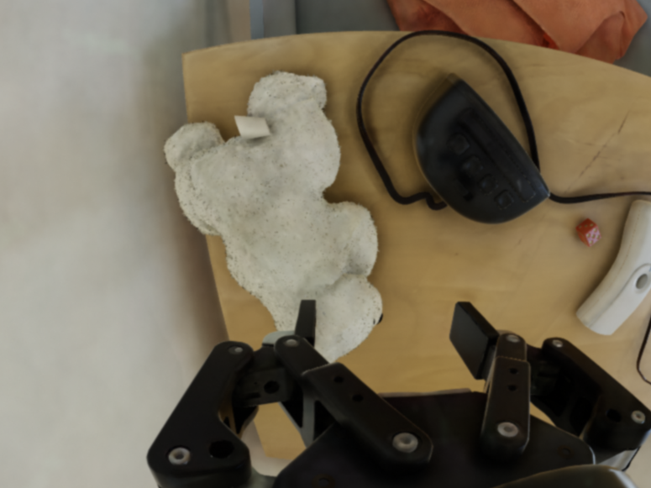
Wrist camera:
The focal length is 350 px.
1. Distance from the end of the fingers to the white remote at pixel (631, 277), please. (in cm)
22.8 centimetres.
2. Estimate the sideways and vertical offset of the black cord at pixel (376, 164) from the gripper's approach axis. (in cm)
0.6 centimetres right and 7.0 centimetres up.
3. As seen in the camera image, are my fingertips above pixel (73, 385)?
Yes.
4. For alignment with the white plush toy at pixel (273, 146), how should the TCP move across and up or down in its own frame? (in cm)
5.7 centimetres left and 8.1 centimetres up.
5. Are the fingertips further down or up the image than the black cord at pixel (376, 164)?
Down.
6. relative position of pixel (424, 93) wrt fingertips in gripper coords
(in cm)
3.7 centimetres right, 11.9 centimetres up and 7.5 centimetres forward.
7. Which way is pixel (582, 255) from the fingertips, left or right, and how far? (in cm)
19.2 centimetres right.
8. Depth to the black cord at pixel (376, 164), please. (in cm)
22.8 centimetres.
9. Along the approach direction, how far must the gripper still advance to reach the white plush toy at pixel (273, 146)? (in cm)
3.3 centimetres.
